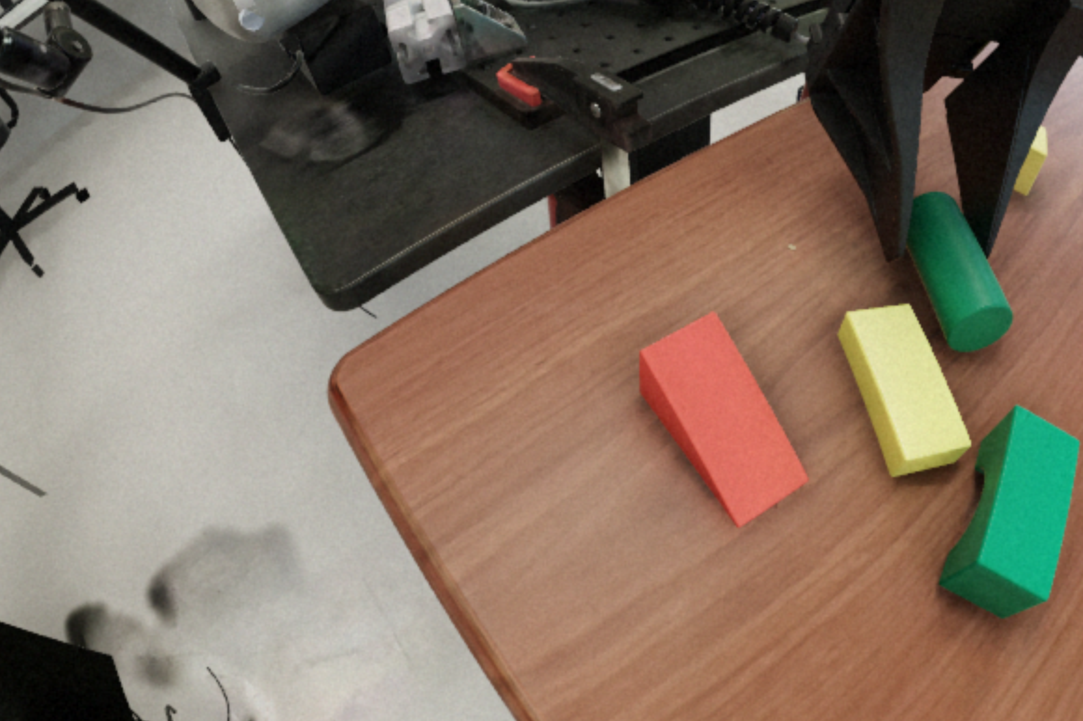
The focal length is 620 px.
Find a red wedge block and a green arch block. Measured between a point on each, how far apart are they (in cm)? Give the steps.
Red wedge block: at (757, 464), depth ≈ 19.1 cm
Green arch block: at (1028, 494), depth ≈ 14.7 cm
Difference in the image plane ≈ 8.0 cm
Depth difference = 19.1 − 14.7 = 4.4 cm
Straight-line distance = √(difference in the image plane² + depth difference²) = √(8.0² + 4.4²) = 9.1 cm
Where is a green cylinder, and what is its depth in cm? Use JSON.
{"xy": [970, 293], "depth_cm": 18.3}
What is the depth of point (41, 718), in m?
0.68
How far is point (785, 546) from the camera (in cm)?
18.4
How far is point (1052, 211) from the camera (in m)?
0.23
